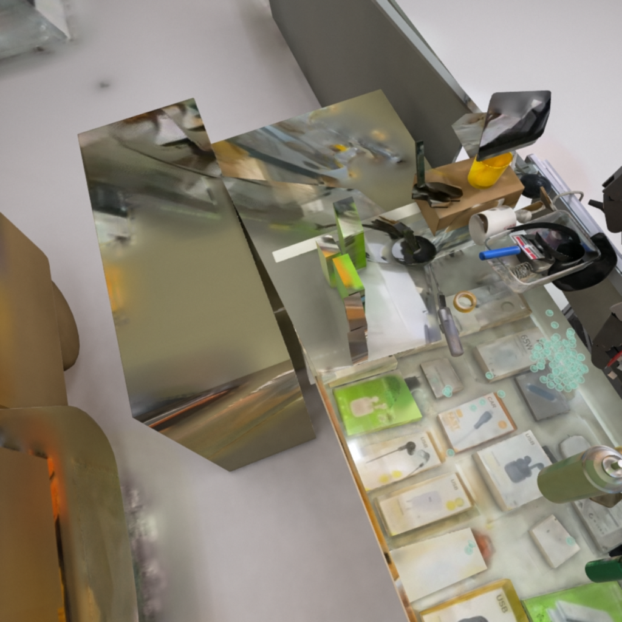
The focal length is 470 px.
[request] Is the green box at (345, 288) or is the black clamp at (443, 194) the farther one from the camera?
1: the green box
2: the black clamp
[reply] 2
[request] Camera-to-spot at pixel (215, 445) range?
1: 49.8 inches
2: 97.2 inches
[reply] 1
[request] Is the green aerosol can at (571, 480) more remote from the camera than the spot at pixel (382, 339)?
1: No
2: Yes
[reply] 1
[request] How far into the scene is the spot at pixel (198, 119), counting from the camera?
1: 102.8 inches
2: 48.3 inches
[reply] 2
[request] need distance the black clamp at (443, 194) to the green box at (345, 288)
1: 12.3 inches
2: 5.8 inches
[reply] 1
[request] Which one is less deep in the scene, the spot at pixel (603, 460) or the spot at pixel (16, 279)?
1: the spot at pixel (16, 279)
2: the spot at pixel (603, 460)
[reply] 2
